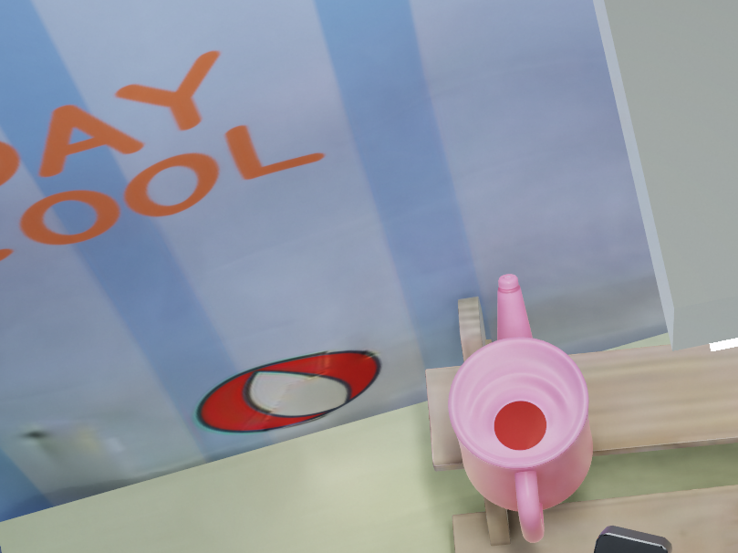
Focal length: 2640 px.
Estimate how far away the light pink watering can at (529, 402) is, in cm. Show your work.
Actual span ≈ 10.1 cm
Edges: (460, 449), (579, 368)
Apparent span = √((579 − 460)² + (449 − 368)²) = 144 px
Distance = focal length × actual span / apparent span = 2640 × 10.1 / 144 = 185.2 cm
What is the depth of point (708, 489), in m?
2.05
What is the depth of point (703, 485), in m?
2.10
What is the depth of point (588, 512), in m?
2.05
